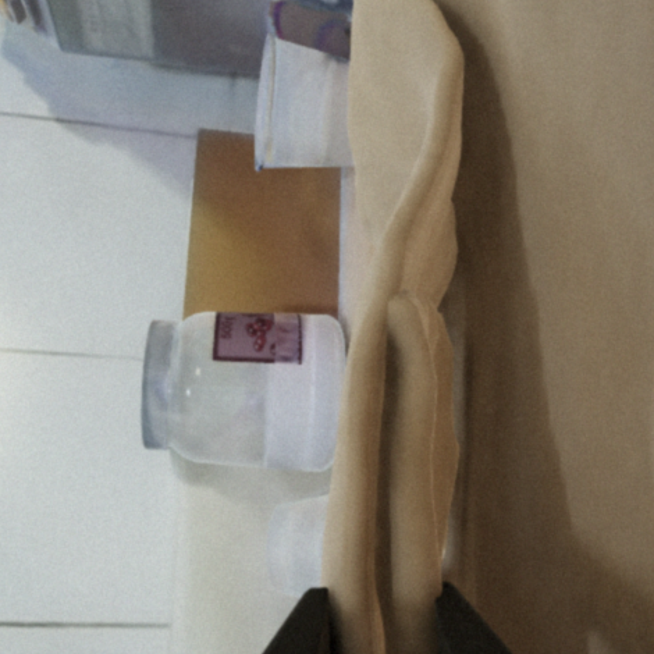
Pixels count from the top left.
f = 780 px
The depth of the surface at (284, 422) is 64 cm.
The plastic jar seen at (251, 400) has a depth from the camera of 63 cm.
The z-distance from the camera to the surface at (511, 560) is 16 cm.
